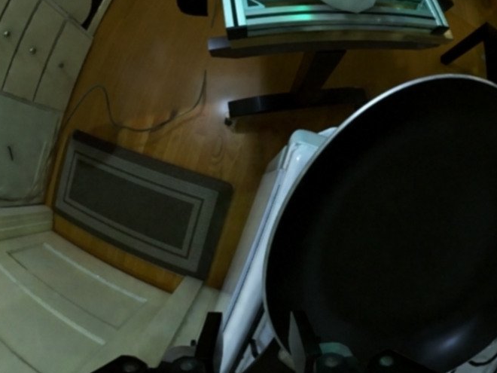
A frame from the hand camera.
Input: Vertical misalignment, gripper frame, to the stove grate at (239, 356): how much and which way in cm? Answer in JSON. Use signs: + is up.
Output: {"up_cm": -11.7}
Input: How far should you strafe to line up with the stove grate at (239, 356) in cm? Answer in JSON. Positive means right.
Output: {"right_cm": -1.3}
Input: What's the distance to the stove grate at (239, 356) from the camera position in cm? Answer in JSON.
Output: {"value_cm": 20.4}
Input: Straight-line distance, gripper fingertips to the spot at pixel (254, 336) in cm? Answer in JSON.
Output: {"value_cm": 15.9}
Input: Is 10 centimeters more than the distance from the fingertips to the spot at pixel (456, 222)? Answer in JSON.
Output: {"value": false}
